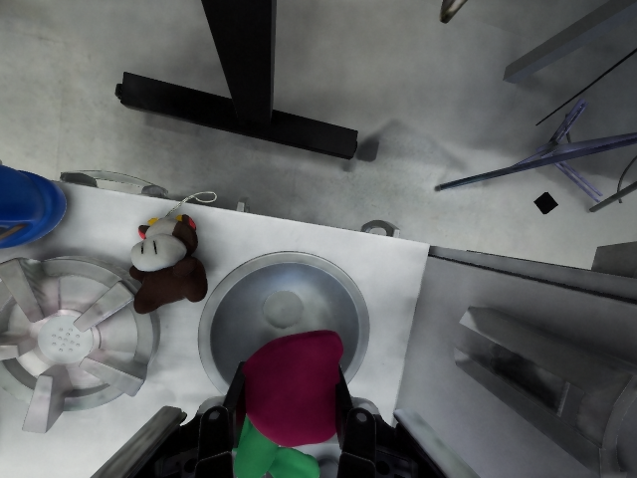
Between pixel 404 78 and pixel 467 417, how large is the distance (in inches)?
30.69

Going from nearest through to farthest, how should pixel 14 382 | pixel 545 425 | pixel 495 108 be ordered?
pixel 545 425, pixel 14 382, pixel 495 108

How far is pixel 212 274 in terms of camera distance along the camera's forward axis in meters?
0.189

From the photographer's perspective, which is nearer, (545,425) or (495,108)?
(545,425)

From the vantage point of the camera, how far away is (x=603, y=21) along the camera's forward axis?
1.791ft

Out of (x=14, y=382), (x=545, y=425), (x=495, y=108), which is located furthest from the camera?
(x=495, y=108)

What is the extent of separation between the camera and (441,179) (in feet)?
2.384

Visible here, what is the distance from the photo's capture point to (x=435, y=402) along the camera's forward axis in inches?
7.97

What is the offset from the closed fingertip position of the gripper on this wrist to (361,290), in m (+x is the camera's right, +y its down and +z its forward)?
(0.060, -0.036, 0.082)

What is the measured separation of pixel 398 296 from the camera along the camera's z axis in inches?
9.26

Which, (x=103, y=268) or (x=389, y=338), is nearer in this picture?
(x=103, y=268)

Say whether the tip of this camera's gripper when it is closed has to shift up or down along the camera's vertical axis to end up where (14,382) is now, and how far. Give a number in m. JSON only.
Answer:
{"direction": "down", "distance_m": 0.030}

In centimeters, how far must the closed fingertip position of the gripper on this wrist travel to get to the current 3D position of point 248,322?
12.9

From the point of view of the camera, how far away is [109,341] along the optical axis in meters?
0.163

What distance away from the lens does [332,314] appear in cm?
26.4

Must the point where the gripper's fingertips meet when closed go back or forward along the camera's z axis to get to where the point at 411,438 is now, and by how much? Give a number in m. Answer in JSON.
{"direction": "back", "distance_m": 0.053}

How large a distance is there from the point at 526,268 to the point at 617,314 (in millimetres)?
44

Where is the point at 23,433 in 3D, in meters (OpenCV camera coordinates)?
(-0.261, 0.171, 0.162)

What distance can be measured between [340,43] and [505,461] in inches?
32.26

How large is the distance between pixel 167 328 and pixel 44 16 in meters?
0.843

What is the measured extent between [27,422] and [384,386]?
30.6cm

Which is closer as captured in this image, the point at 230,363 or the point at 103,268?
the point at 103,268

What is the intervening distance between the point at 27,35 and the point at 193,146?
1.454ft

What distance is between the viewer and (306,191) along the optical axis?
2.075 ft

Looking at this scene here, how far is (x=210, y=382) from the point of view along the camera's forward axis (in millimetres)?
198

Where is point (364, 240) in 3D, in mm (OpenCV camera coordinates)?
(40, 1, 221)

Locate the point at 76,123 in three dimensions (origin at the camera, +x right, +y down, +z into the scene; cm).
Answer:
(-61.3, -28.8, 48.0)
